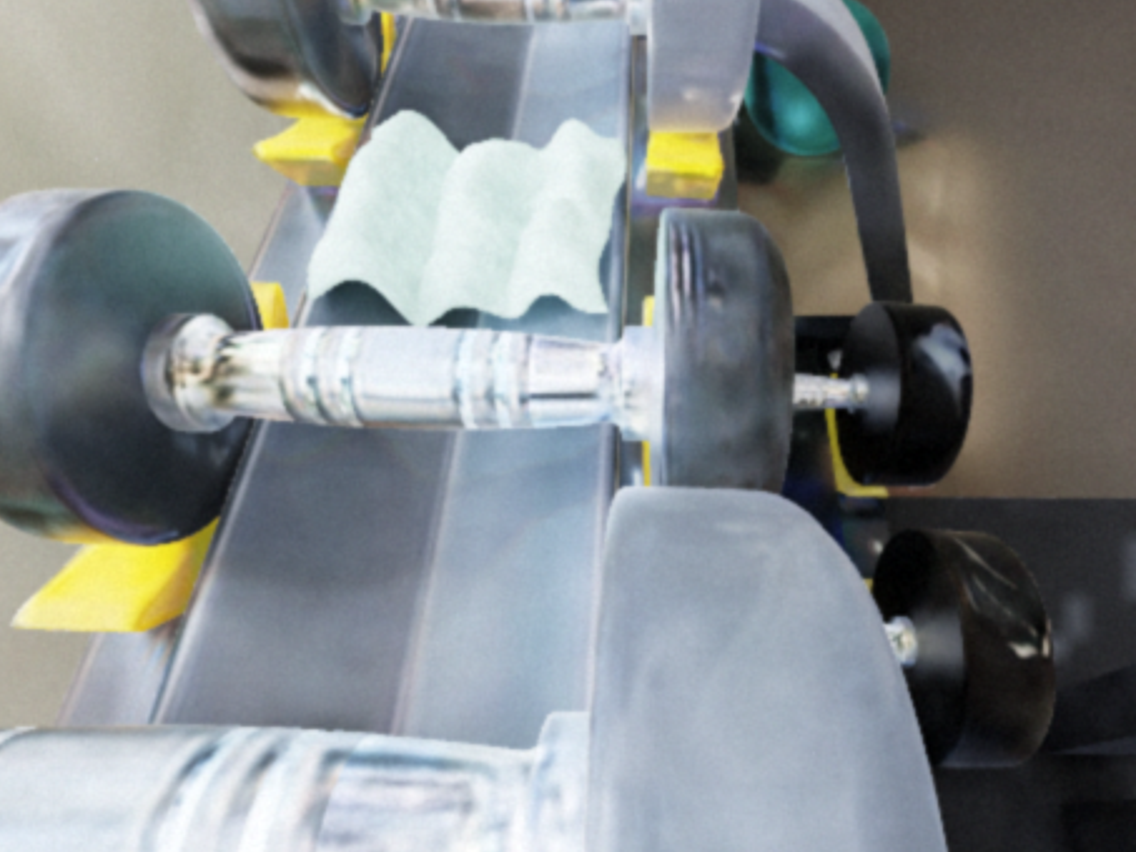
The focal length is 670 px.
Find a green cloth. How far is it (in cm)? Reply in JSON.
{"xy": [470, 236], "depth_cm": 27.8}
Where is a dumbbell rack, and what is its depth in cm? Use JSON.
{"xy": [866, 139], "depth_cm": 53.0}
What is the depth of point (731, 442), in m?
0.168
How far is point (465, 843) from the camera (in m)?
0.093
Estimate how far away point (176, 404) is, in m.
0.199
